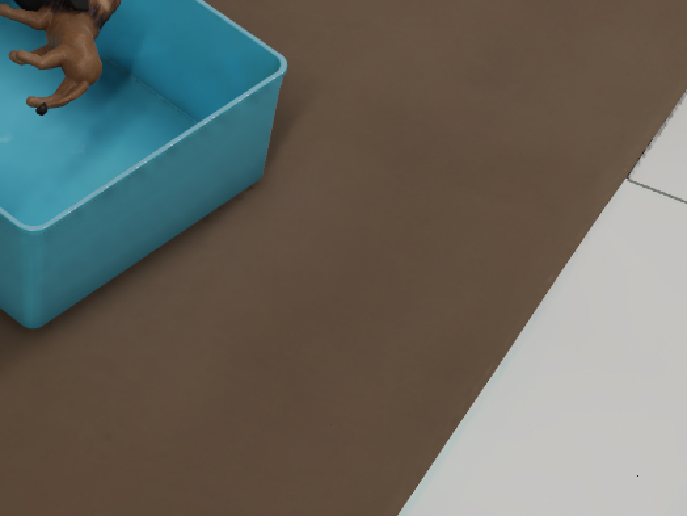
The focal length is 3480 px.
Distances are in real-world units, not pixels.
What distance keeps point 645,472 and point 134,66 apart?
492mm

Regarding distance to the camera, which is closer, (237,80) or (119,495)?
(119,495)

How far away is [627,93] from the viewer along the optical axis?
249.2 centimetres

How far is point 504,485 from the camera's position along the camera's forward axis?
2.22 meters

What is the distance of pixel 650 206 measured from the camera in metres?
2.41

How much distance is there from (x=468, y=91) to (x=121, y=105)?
0.25m

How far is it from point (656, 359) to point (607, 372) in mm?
36

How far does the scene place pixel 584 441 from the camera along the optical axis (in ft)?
7.38

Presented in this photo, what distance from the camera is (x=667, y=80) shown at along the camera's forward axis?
250.4 centimetres

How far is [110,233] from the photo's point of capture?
90.10 inches

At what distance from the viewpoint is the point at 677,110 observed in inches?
98.14

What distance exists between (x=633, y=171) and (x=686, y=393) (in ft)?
0.72

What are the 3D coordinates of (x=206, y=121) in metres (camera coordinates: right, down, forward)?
(-0.090, -0.090, 2.295)

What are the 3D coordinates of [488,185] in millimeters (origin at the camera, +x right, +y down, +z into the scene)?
(101, -50, 2419)

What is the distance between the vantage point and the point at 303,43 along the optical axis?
2513 millimetres

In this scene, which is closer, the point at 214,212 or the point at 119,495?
the point at 119,495
